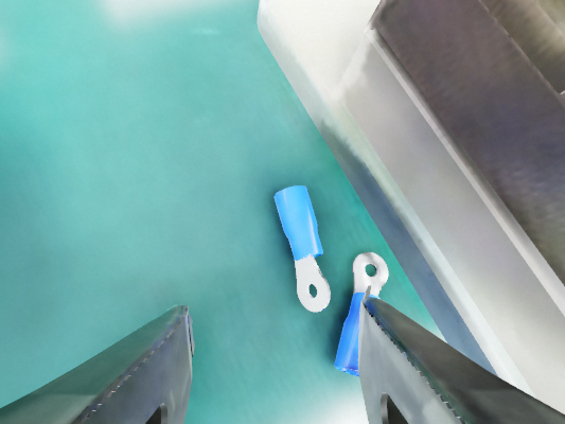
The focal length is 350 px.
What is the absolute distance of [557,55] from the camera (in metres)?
0.073

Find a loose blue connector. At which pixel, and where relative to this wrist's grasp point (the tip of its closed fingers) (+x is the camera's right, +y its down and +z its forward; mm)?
(300,232), offset (7, -18, 42)

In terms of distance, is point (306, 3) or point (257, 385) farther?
point (306, 3)

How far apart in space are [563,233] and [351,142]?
0.070 meters

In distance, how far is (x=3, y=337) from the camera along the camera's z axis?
102 millimetres

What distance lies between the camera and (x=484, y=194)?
9.6cm

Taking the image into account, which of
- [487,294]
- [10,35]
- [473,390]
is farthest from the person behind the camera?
[10,35]

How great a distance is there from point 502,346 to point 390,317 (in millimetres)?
79

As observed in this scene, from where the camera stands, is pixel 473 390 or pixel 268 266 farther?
pixel 268 266

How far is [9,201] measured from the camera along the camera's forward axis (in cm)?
11.5

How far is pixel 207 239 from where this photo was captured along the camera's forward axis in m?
0.123

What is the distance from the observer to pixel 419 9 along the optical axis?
0.095 metres

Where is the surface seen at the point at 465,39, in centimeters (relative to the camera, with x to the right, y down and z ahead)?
(4.6, -4.4, 8.8)

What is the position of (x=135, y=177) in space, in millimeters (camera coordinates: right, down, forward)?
(-53, -12, 125)

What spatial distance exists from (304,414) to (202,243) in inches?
2.55

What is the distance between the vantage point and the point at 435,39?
9.5 cm

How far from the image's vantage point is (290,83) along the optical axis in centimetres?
15.1
